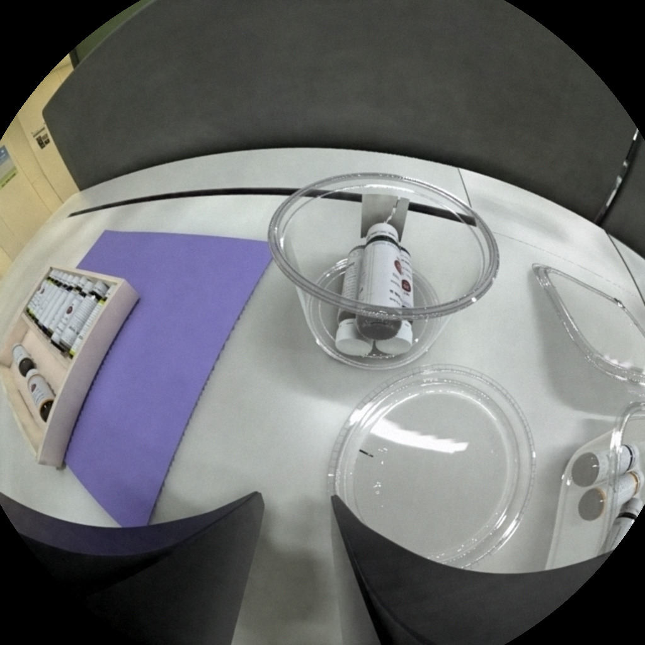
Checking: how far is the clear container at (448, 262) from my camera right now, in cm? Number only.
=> 15.1
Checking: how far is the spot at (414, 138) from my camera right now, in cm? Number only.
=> 31.9
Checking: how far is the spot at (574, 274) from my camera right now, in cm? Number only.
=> 18.5
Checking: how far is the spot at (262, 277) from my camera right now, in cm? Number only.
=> 19.8
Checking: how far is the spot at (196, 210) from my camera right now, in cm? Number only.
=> 27.4
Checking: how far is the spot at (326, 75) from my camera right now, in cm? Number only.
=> 26.3
